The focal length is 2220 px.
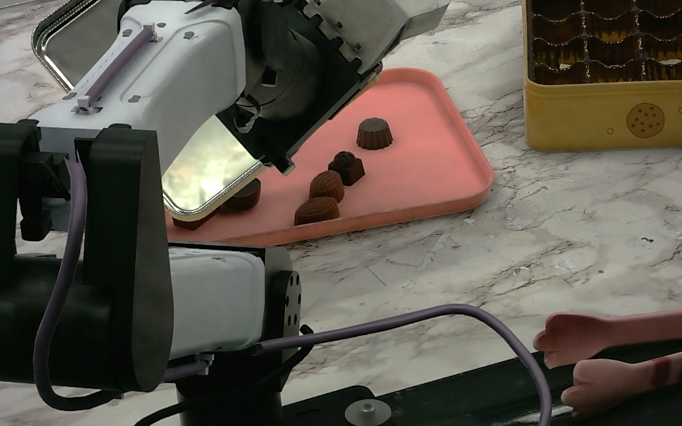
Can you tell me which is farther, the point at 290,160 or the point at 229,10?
the point at 290,160

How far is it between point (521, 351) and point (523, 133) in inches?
16.84

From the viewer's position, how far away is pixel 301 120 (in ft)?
4.60

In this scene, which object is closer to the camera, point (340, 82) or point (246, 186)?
point (340, 82)

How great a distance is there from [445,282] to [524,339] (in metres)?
0.09

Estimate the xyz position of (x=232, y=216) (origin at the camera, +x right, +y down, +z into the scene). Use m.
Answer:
(-0.081, 0.003, 1.658)

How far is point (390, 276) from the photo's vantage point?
1.58 m

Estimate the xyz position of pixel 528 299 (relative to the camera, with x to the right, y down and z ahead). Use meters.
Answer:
(0.130, 0.060, 1.537)

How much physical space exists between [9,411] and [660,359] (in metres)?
0.43

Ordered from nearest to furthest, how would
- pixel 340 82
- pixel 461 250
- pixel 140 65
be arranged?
pixel 140 65
pixel 340 82
pixel 461 250

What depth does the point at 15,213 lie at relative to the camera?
1.05 meters

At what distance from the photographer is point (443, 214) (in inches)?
64.72

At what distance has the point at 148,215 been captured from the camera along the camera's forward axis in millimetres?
1047

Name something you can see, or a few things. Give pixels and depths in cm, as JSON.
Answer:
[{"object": "dark round chocolate", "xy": [375, 136], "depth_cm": 172.4}, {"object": "gold chocolate box", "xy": [596, 130], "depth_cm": 169.7}, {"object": "dark square chocolate", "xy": [355, 170], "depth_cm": 168.4}]

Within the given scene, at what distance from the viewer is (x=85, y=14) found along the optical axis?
156.1 centimetres

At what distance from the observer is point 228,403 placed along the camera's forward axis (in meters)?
1.31

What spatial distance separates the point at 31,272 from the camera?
105.7 cm

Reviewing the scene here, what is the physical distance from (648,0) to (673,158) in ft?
0.64
